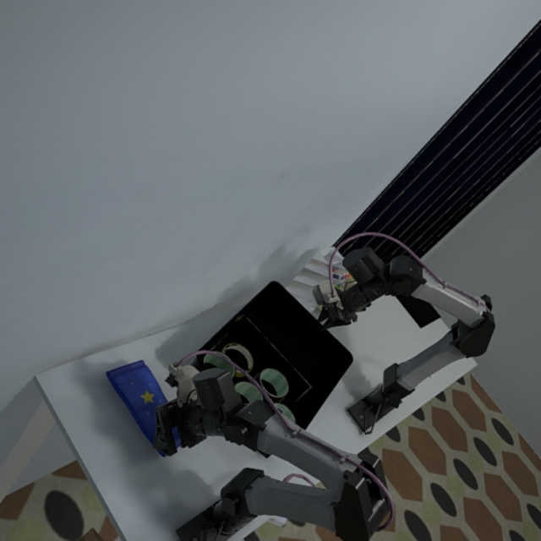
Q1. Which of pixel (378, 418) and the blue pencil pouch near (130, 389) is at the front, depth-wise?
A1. The blue pencil pouch near (130, 389).

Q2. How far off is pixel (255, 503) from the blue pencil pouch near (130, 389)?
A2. Around 1.2ft.

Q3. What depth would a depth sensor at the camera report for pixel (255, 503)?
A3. Around 3.9ft.

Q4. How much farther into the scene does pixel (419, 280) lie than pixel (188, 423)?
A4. Around 0.6ft.

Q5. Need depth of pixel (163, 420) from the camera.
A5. Around 4.0ft.

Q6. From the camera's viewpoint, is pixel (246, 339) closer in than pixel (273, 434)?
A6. No.

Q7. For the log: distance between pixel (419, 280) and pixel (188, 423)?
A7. Around 2.0ft.

